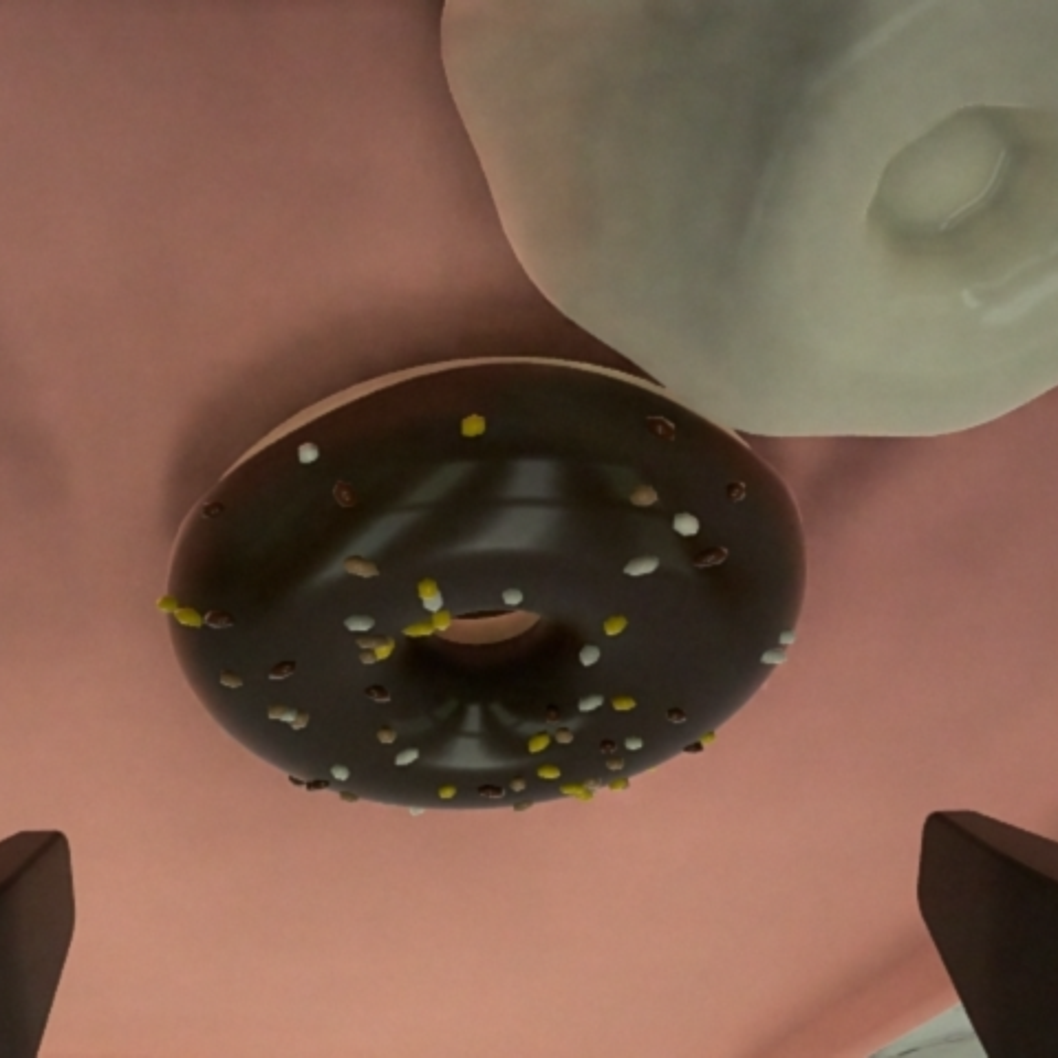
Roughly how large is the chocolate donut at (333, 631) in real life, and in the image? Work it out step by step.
Physical span ≈ 6.3 cm
Opposite edges: (165, 592), (808, 578)
Span in pixels = √((808 - 165)² + (592 - 578)²) = 643 px
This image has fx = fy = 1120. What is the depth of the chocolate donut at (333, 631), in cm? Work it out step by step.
Distance from the camera = focal length · physical span / span in pixels = 1120 · 6.3 / 643 = 11.0 cm
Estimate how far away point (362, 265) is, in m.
0.101
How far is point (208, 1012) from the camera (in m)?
0.240
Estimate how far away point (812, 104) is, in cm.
6.0
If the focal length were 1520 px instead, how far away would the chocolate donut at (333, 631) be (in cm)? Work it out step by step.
Distance from the camera = focal length · physical span / span in pixels = 1520 · 6.3 / 643 = 14.9 cm
